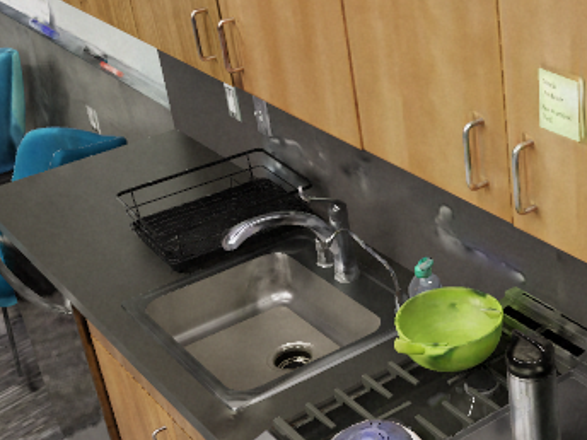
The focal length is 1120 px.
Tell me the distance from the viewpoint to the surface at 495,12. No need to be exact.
~145 cm
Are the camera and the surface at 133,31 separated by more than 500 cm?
no
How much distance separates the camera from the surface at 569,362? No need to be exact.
~193 cm
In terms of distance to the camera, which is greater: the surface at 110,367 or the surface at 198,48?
the surface at 110,367
